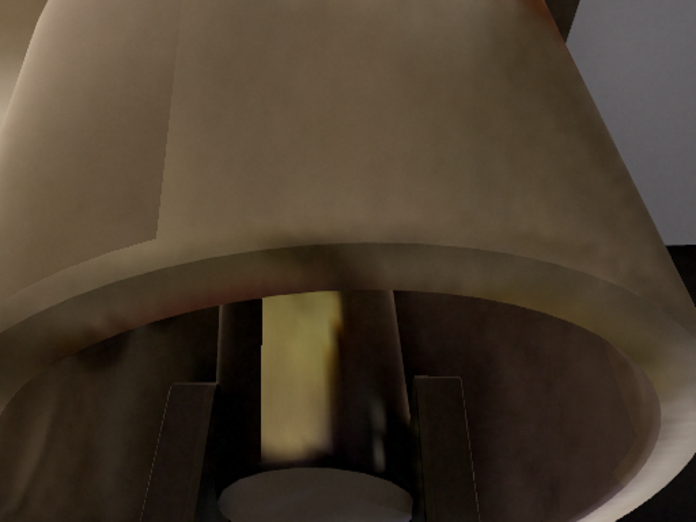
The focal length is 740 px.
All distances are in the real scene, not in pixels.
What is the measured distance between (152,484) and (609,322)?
59mm

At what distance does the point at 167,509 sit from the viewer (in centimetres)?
9.1

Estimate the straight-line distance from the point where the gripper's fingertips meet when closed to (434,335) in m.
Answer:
0.037

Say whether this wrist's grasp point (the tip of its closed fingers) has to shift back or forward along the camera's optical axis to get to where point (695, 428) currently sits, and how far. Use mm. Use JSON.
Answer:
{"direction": "back", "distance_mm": 28}

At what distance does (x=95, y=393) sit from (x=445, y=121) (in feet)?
0.252

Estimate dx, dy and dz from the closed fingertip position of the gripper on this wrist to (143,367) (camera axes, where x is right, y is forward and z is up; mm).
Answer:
(-31, 15, 6)

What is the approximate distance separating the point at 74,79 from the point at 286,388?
0.049 meters

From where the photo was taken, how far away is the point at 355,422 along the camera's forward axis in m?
0.103

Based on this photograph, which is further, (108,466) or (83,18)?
(108,466)

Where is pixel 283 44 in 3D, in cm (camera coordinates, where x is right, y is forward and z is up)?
(-0.6, 7.0, 2.0)

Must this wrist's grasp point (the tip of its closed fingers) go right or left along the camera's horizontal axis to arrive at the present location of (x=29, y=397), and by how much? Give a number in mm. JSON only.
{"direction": "left", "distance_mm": 37}

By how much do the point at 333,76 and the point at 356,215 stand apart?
0.057 feet

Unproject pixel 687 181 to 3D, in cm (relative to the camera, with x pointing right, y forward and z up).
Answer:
(6.7, 14.7, 1.6)

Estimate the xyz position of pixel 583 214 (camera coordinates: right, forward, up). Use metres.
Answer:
(0.020, 0.064, 0.004)

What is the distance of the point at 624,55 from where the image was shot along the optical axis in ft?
0.400

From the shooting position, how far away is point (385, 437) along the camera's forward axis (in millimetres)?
105

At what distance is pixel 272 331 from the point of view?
110 millimetres

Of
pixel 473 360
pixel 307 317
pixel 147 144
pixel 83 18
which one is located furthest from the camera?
pixel 473 360

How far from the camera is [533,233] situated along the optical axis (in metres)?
0.059

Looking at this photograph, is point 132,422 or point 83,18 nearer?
point 83,18

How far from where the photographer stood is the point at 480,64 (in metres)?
0.074

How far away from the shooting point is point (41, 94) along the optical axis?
0.081m

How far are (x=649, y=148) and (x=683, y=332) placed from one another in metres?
0.080

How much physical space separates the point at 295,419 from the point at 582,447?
0.041 metres

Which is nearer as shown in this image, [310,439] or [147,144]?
[147,144]

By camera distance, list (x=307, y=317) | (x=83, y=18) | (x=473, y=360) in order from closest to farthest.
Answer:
(x=83, y=18) → (x=307, y=317) → (x=473, y=360)

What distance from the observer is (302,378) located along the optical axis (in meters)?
0.104
